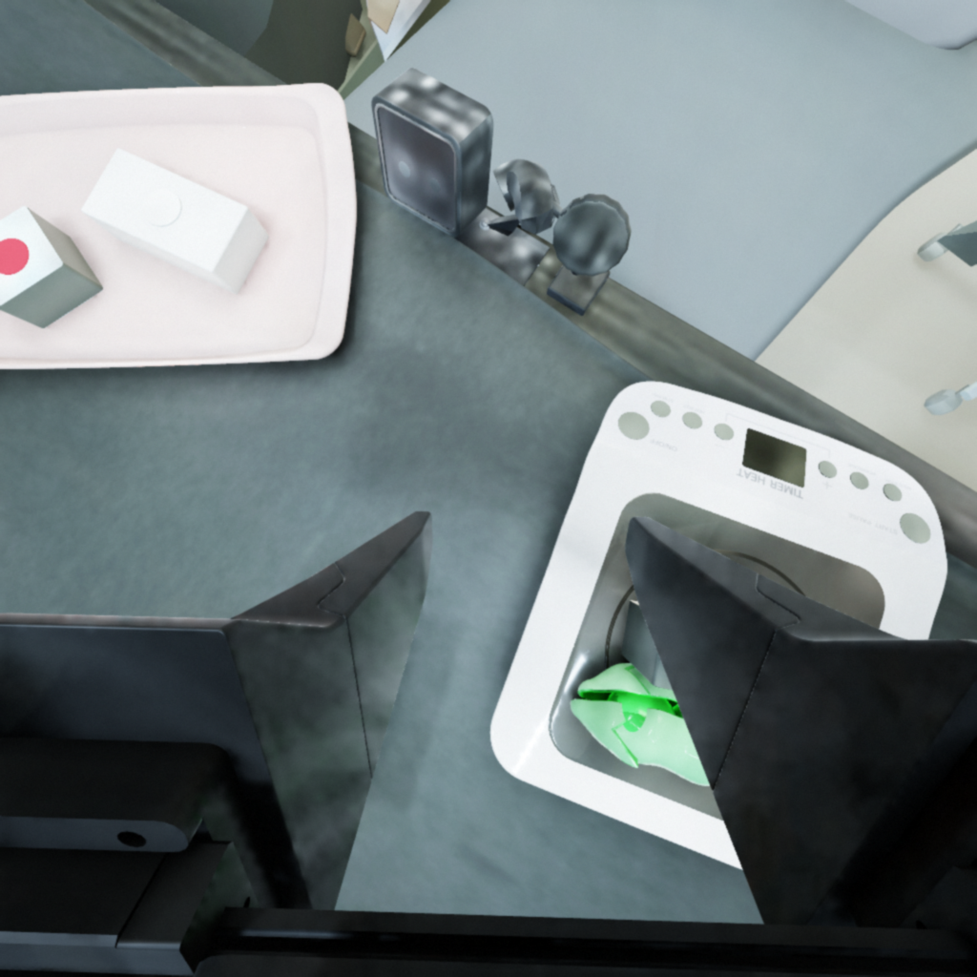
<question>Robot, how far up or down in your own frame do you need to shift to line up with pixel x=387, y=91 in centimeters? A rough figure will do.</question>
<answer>About 13 centimetres up.</answer>
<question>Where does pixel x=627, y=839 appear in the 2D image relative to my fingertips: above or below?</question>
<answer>Pixel x=627, y=839 appears below the fingertips in the 2D image.</answer>
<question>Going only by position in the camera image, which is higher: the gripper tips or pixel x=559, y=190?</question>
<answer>In the camera image, pixel x=559, y=190 appears higher than the gripper tips.</answer>
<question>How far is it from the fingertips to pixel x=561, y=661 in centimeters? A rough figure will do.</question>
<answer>Distance is 9 centimetres.</answer>
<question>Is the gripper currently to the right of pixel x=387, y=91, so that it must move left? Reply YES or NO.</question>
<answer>YES</answer>
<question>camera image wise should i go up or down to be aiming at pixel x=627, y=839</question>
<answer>Down, as the camera sees it.</answer>
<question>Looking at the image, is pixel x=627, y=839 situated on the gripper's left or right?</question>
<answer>Right, that's it.</answer>
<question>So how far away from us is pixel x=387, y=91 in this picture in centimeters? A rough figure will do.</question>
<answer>18 centimetres or so.</answer>
